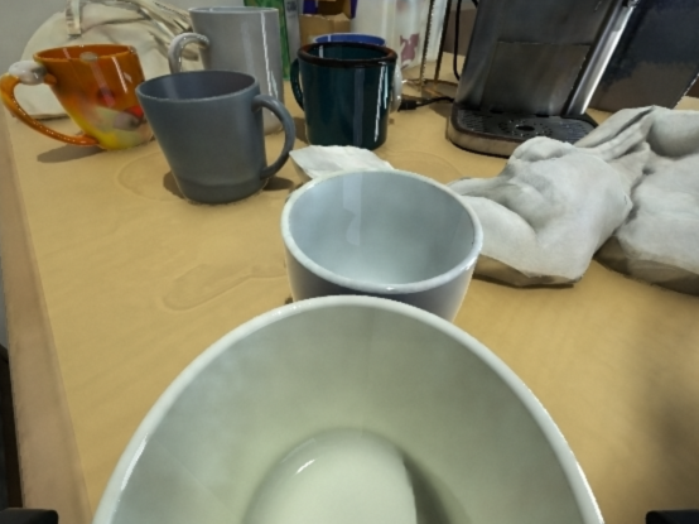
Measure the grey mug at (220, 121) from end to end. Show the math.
Physical size: about 11.7 cm
Opposite edges: (196, 70), (254, 194)
Size in pixels = sqrt((254 - 196)^2 + (194 - 70)^2) = 137 px
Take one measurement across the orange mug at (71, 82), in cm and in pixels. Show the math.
Physical size: about 10.7 cm
Opposite edges: (69, 46), (77, 144)
Size in pixels = sqrt((77 - 69)^2 + (144 - 46)^2) = 98 px
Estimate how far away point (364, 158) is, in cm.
30.2
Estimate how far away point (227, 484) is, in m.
0.092
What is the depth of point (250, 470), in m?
0.104
